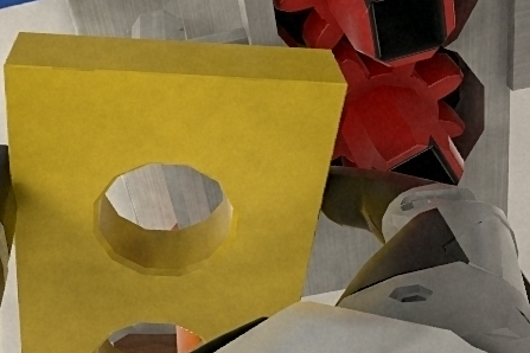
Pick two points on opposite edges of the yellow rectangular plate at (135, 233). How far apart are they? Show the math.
Real size ~ 5.8 cm
Opposite edges: (14, 241), (317, 222)
Size in the image = sqrt((317 - 14)**2 + (241 - 222)**2) = 304 px
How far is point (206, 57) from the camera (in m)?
0.124
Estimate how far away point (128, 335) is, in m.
0.337
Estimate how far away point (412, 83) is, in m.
0.185
